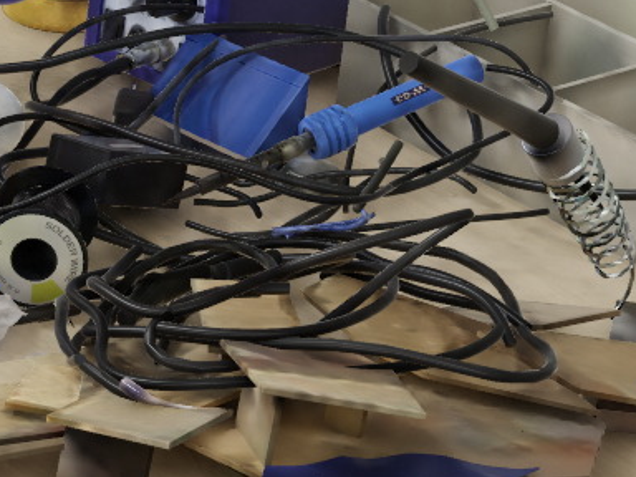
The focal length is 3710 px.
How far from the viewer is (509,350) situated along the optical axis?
1817 millimetres

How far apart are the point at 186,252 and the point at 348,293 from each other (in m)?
0.084

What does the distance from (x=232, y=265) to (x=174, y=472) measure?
0.179 m

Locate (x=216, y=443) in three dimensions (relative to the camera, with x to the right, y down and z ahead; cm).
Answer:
(-4.7, 9.5, 172.4)

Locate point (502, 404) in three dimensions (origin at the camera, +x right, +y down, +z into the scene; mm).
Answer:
(89, 80, 1802)

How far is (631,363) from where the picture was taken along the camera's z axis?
184.9 centimetres

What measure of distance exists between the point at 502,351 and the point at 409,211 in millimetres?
225

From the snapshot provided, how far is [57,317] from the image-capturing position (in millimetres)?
1761

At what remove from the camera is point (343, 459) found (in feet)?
5.581

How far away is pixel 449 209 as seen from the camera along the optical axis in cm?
204.3

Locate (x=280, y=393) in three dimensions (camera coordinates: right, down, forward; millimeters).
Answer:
(-17, 70, 1672)

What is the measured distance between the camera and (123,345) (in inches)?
70.81

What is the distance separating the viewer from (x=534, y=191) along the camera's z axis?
1982 mm

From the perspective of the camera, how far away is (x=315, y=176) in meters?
2.008

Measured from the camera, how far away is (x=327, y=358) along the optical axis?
1734 millimetres

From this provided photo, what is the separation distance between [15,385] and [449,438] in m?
0.207
